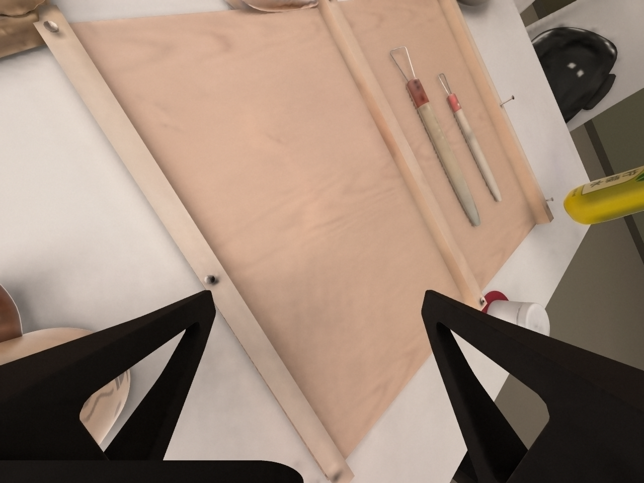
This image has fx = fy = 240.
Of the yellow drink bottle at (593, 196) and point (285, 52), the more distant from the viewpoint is the yellow drink bottle at (593, 196).
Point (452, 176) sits 36.4 centimetres from the camera.
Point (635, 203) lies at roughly 32.3 centimetres from the camera.
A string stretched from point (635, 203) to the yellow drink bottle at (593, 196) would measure 4.0 centimetres.
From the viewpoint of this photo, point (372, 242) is 29.5 centimetres away.
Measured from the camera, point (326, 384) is 24.7 centimetres away.
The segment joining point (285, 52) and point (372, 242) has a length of 24.1 centimetres.
